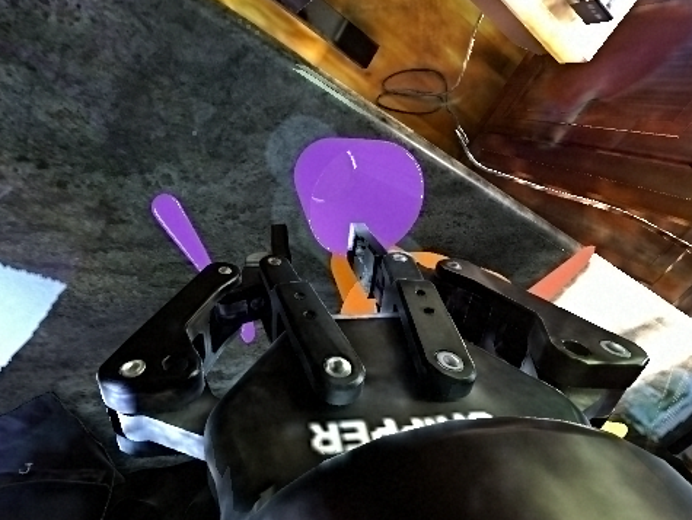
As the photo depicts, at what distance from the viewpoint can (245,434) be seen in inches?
2.51

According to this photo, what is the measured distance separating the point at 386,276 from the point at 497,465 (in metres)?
0.087

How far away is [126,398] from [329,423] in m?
0.045

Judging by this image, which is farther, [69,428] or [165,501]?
[165,501]

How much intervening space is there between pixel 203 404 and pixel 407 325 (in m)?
0.056

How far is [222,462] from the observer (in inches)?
2.38

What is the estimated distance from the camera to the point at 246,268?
125mm

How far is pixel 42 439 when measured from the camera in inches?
11.55

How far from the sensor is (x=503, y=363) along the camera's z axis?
0.094 metres

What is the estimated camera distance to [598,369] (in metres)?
0.096

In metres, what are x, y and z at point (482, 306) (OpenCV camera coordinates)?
(0.045, 0.018, 0.132)

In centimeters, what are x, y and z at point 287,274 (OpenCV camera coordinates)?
(-2.2, 0.6, 11.4)

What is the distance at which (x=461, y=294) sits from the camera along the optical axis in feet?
0.470

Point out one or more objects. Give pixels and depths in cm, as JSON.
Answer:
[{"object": "purple plastic utensil", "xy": [190, 239], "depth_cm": 25.7}, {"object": "coral red plastic utensil", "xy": [561, 277], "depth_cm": 22.7}, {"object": "purple cup", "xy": [388, 171], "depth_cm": 24.9}]

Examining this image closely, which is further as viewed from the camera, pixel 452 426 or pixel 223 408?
pixel 223 408

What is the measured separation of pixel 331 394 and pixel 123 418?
4.9 centimetres

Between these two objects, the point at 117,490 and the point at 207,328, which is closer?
the point at 207,328

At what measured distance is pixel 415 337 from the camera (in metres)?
0.089
